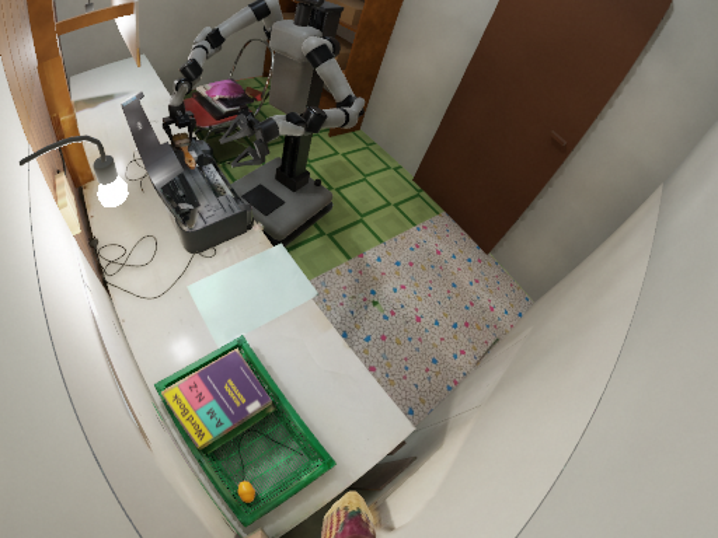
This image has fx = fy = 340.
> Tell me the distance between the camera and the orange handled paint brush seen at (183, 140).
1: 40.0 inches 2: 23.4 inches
1
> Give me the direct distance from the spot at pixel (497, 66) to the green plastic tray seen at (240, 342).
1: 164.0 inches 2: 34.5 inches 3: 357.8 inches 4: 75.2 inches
4
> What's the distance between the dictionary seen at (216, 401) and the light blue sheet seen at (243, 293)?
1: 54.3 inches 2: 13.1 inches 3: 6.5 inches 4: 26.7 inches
2
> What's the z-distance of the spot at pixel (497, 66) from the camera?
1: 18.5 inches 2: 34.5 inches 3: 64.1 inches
3
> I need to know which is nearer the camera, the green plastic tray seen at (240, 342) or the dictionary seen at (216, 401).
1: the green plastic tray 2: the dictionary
2
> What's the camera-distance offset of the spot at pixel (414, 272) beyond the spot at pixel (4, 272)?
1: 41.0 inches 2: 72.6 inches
2
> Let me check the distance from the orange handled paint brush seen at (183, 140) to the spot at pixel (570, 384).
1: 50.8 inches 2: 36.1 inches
1
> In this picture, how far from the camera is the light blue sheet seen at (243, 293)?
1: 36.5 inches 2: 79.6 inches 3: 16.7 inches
1
